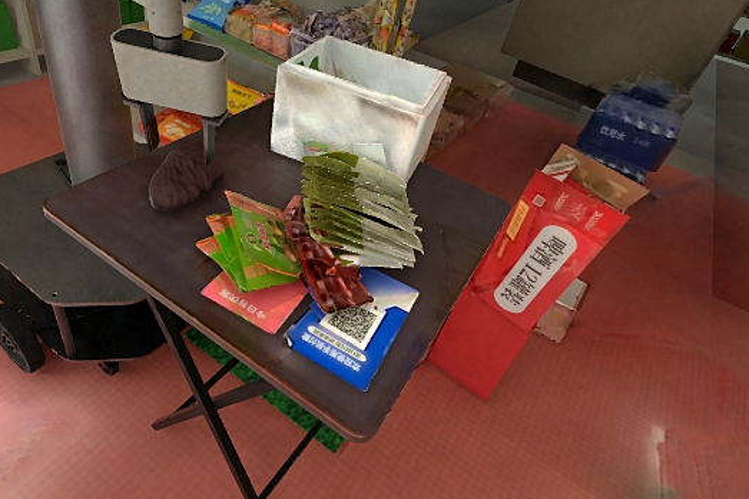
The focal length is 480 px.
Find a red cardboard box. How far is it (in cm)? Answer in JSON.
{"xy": [556, 214], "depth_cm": 102.0}
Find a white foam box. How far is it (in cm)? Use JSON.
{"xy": [394, 115], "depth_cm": 80.2}
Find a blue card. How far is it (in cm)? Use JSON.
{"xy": [355, 330], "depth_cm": 63.6}
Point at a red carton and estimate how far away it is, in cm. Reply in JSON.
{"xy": [471, 333], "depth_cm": 135.2}
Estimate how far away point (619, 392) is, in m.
1.530
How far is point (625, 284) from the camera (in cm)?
194.9
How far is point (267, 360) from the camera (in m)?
0.583
